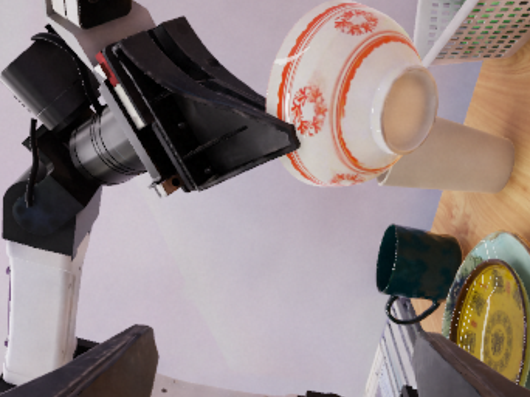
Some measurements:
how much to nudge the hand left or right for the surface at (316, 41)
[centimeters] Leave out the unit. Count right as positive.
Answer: 1.1
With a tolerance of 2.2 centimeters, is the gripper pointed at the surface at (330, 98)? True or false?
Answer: false
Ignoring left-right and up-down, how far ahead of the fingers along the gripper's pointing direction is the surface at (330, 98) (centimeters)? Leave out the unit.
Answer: 17.6
